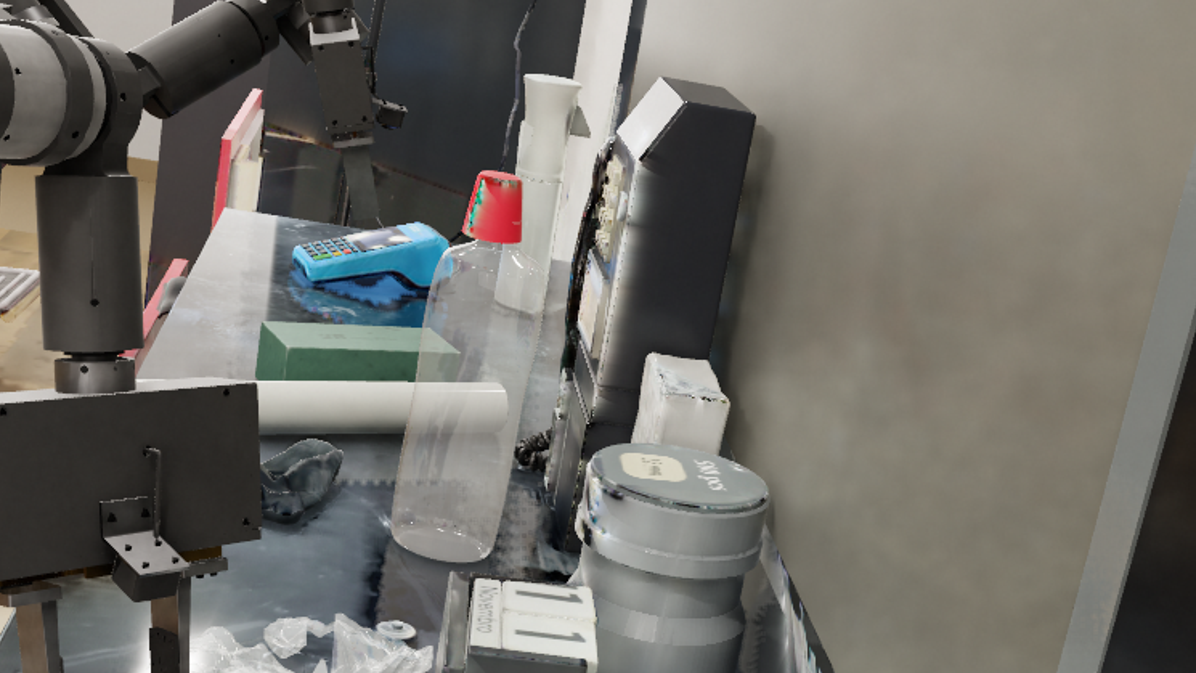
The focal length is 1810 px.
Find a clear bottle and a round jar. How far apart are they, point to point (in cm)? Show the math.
Clear bottle: pixel (488, 289), depth ≈ 121.6 cm
Round jar: pixel (694, 633), depth ≈ 113.0 cm
Difference in the image plane ≈ 26.4 cm
Depth difference = 121.6 - 113.0 = 8.6 cm
Total distance = sqrt(difference in the image plane^2 + depth difference^2) = sqrt(26.4^2 + 8.6^2) = 27.8 cm
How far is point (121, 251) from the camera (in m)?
0.870
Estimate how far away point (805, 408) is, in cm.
110.3
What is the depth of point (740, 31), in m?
1.472
